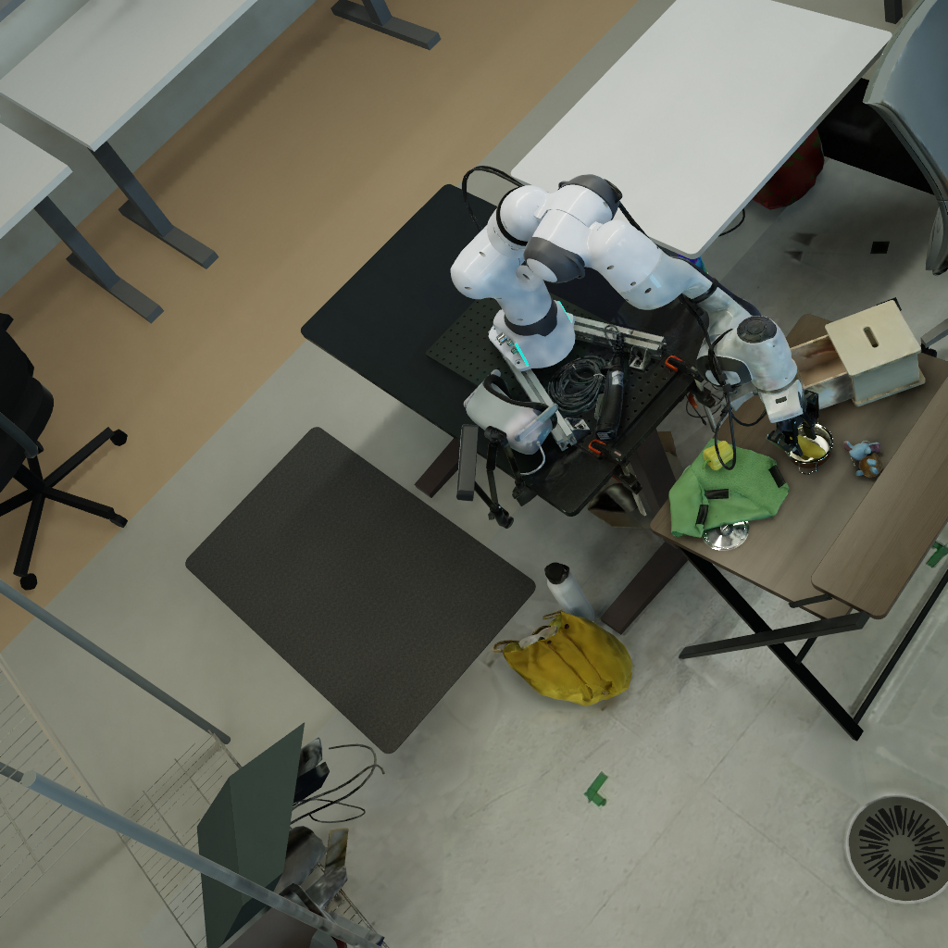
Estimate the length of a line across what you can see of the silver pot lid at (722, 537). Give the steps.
Real span: about 8.9 cm
Edges: (703, 540), (747, 534)
Span in the image = sqrt((747 - 703)^2 + (540 - 534)^2) = 44 px
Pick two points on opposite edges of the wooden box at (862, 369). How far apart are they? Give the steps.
Real span: about 18.3 cm
Edges: (843, 318), (874, 400)
Span in the image = sqrt((874 - 843)^2 + (400 - 318)^2) = 88 px
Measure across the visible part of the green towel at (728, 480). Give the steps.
Real span: about 23.2 cm
Edges: (669, 498), (777, 467)
Span in the image = sqrt((777 - 669)^2 + (498 - 467)^2) = 112 px
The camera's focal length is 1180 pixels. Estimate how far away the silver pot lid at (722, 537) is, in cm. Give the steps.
Depth = focal length * real span / span in the image = 1180 * 8.9 / 44 = 238.7 cm
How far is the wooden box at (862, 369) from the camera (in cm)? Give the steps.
Depth = focal length * real span / span in the image = 1180 * 18.3 / 88 = 245.4 cm
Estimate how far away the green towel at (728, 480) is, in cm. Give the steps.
Depth = focal length * real span / span in the image = 1180 * 23.2 / 112 = 244.4 cm
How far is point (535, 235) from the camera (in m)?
2.183
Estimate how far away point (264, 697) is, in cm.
344.0
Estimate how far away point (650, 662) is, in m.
3.090
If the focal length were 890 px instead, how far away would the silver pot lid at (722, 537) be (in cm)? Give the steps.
Depth = focal length * real span / span in the image = 890 * 8.9 / 44 = 180.0 cm
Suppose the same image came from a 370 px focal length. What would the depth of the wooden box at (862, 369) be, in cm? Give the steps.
Depth = focal length * real span / span in the image = 370 * 18.3 / 88 = 76.9 cm
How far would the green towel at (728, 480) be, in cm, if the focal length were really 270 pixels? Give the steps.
Depth = focal length * real span / span in the image = 270 * 23.2 / 112 = 55.9 cm
